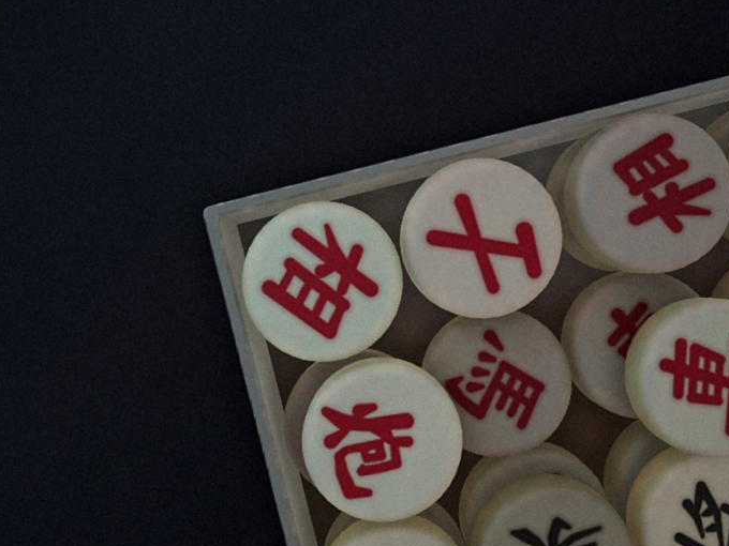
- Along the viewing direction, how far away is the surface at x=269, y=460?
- 0.117 m
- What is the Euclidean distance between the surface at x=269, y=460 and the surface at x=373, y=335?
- 0.027 m
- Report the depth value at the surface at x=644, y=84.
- 0.140 m
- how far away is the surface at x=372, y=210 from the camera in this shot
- 0.135 m
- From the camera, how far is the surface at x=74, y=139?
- 0.140 m
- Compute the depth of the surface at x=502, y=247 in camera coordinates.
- 0.117 m
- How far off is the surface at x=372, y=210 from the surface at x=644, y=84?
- 0.059 m
